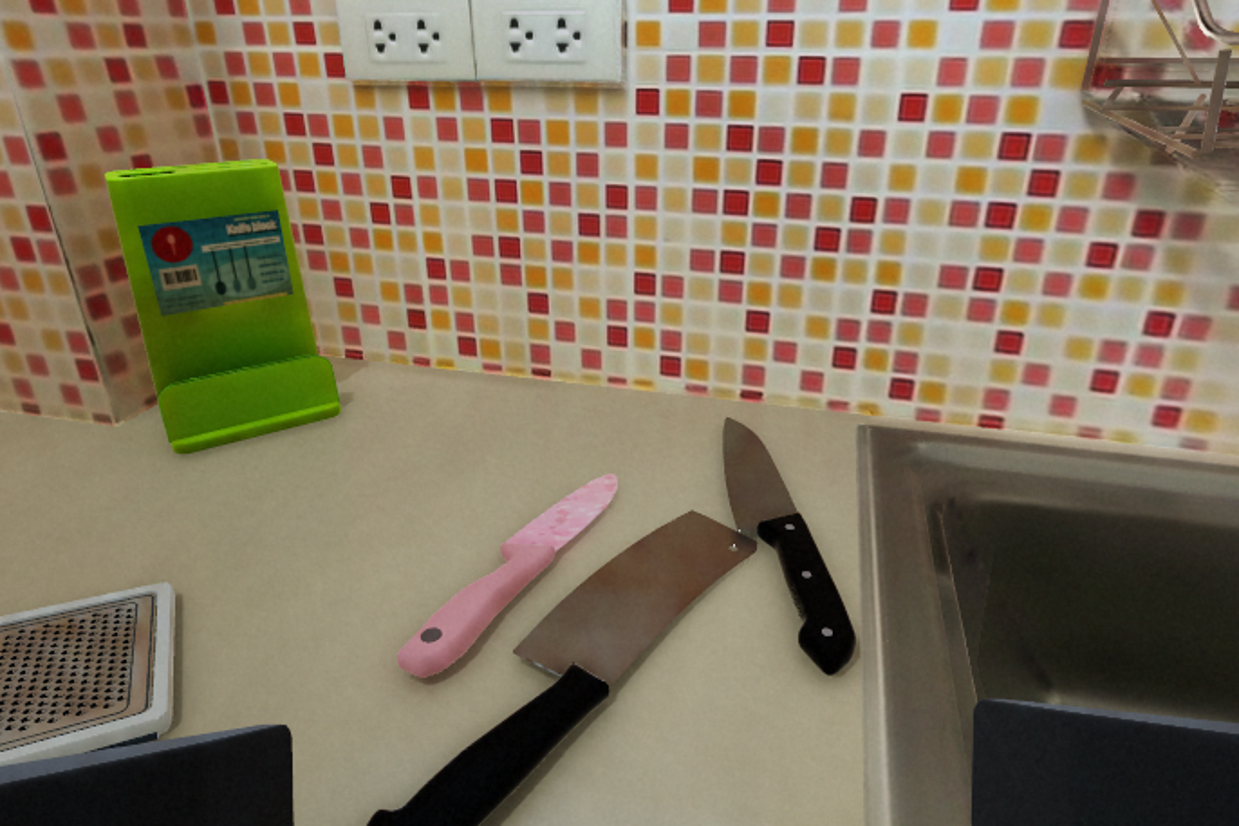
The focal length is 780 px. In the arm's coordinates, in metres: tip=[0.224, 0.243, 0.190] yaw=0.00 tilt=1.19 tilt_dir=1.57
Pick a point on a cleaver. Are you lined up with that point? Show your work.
Cleaver: pixel (466, 792)
Spot straight below the gripper: below the image
Gap right in the image ≈ -0.066 m
Gap up in the image ≈ 0.167 m
Image right, in the arm's axes = (cos(yaw), sin(yaw)) = (cos(0.00), sin(0.00)) = (1.000, 0.000)
Image up, in the arm's axes = (-sin(yaw), cos(yaw)) = (0.000, 1.000)
Move = gap right · image right + gap up · image up = -0.066 · (1.000, 0.000) + 0.167 · (0.000, 1.000) = (-0.066, 0.167) m
Goal = tip + move = (0.224, 0.243) + (-0.066, 0.167) = (0.158, 0.410) m
Length of the move = √((-0.066)² + 0.167²) = 0.180 m
Lined up (within 0.02 m)? 0.180 ≥ 0.02, so no
